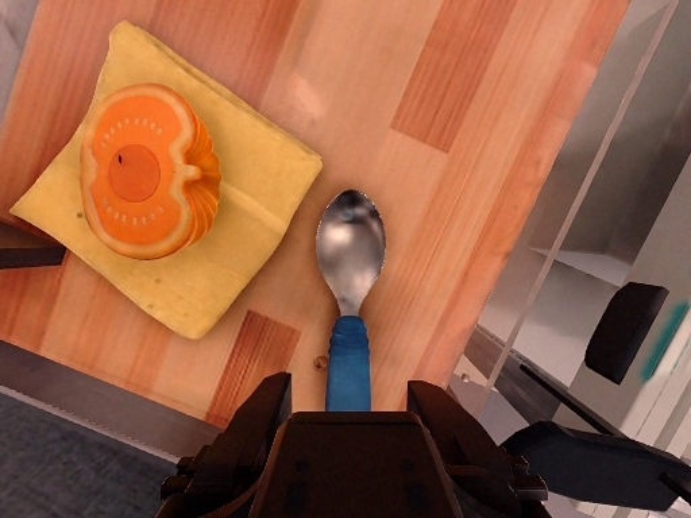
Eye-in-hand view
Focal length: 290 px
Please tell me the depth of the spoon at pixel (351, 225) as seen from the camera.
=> 5.4 inches.
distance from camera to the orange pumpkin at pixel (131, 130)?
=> 4.1 inches.
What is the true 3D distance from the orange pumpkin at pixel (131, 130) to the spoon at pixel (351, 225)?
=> 3.6 inches.
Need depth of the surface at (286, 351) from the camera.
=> 5.8 inches.
